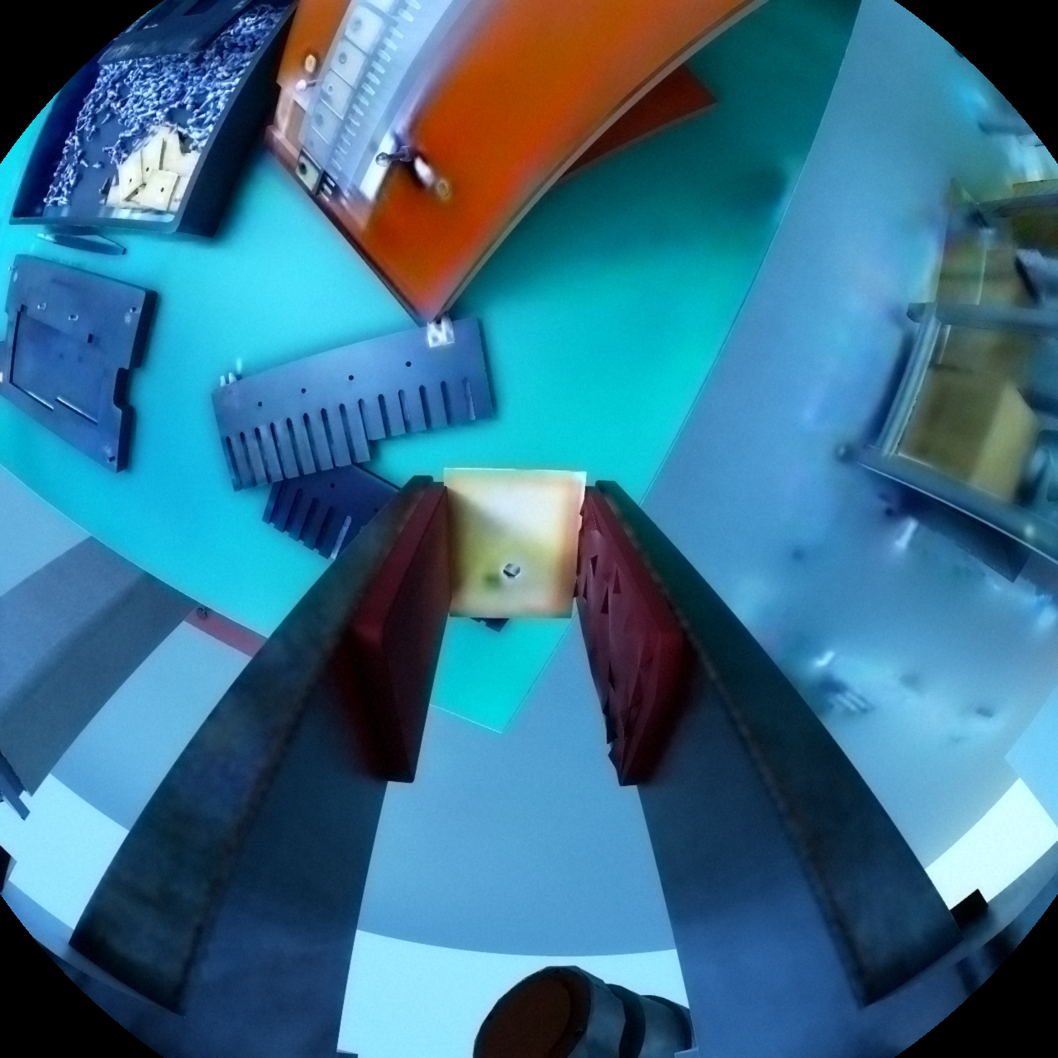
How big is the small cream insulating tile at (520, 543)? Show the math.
True span ≈ 2.2 cm
Endpoints: (449, 542), (577, 545)
Apparent span = √((577 − 449)² + (545 − 542)²) = 128 px
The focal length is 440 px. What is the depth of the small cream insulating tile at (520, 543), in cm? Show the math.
Distance from the camera = focal length × true span / apparent span = 440 × 2.2 / 128 = 7.6 cm
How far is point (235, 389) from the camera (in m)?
0.192
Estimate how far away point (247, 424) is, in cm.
19.9
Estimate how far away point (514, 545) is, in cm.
7.4
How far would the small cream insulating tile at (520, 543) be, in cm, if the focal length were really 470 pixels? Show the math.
Distance from the camera = focal length × true span / apparent span = 470 × 2.2 / 128 = 8.1 cm
